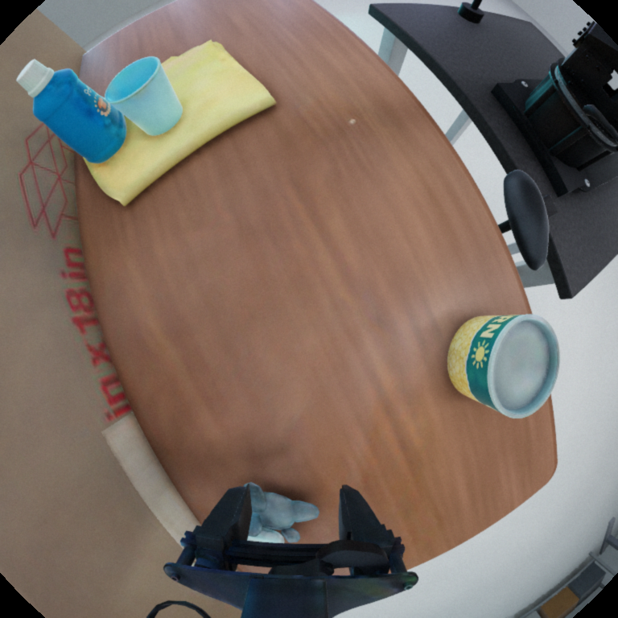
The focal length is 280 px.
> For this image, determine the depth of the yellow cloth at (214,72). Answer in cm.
About 19.0 centimeters
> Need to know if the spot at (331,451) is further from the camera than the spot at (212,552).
Yep
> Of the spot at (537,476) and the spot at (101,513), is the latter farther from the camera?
Nope
